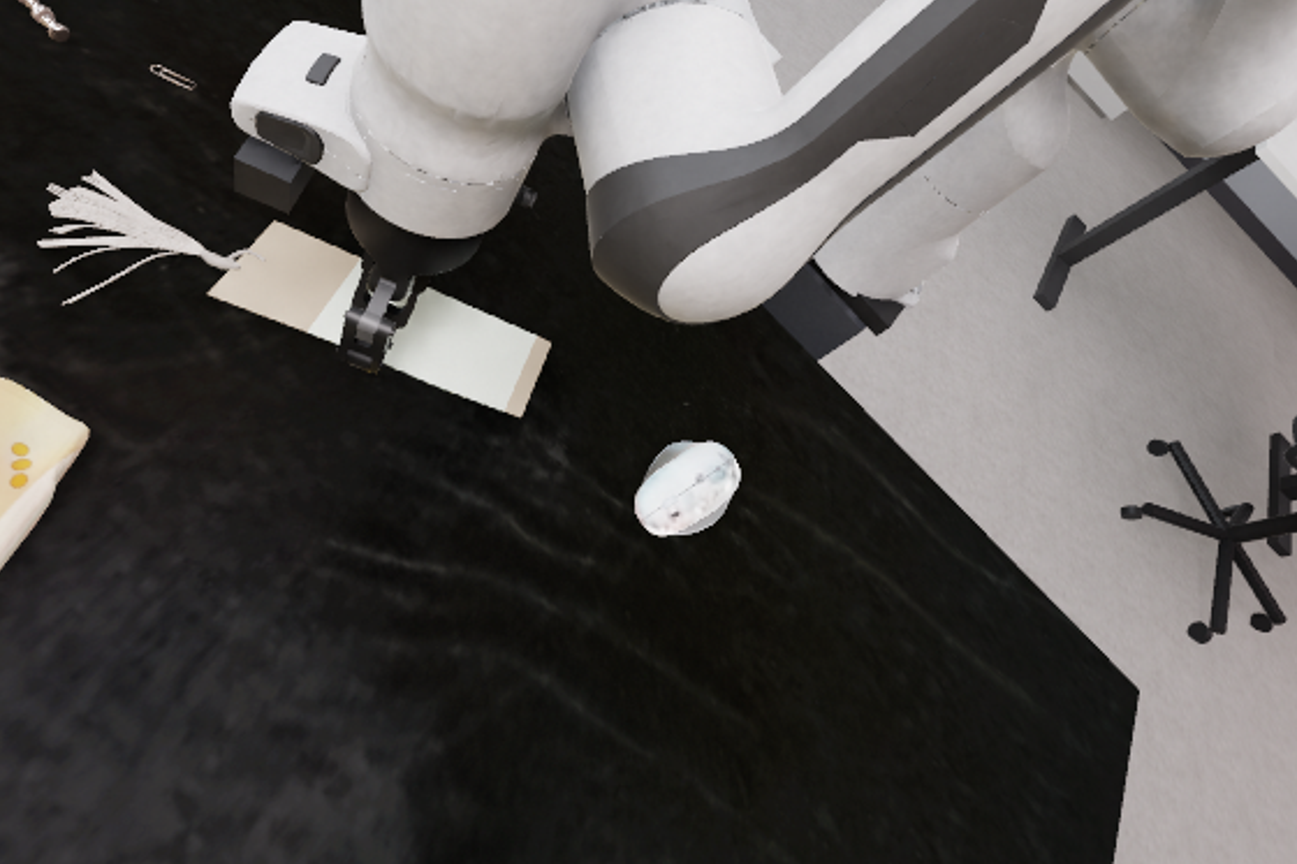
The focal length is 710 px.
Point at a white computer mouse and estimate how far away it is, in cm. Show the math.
Pixel: (686, 476)
Opposite edges: (648, 470), (724, 508)
Size in pixels = √((724 - 648)² + (508 - 470)²) = 85 px
Actual size ≈ 6.9 cm
Distance = focal length × actual size / size in pixels = 710 × 6.9 / 85 = 57.6 cm
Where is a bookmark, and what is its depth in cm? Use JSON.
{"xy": [288, 293], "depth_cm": 47.7}
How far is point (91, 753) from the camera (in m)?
0.347
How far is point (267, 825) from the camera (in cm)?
36.6
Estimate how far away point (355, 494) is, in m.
0.451
